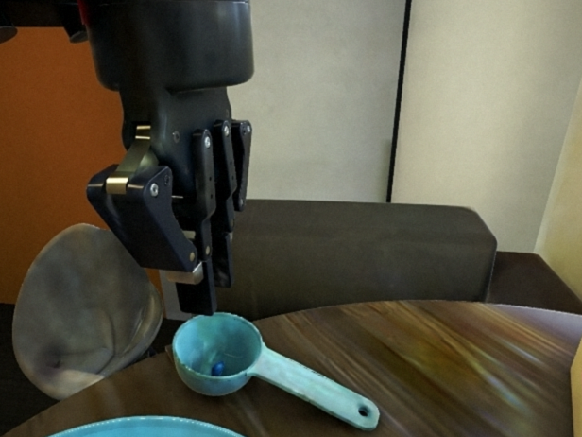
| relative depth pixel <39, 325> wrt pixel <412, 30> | -0.3 m |
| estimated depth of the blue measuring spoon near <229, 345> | 0.3 m |
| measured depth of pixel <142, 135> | 0.2 m |
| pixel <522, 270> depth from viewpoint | 1.3 m |
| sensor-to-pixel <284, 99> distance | 1.6 m |
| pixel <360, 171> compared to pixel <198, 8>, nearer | pixel <198, 8> |
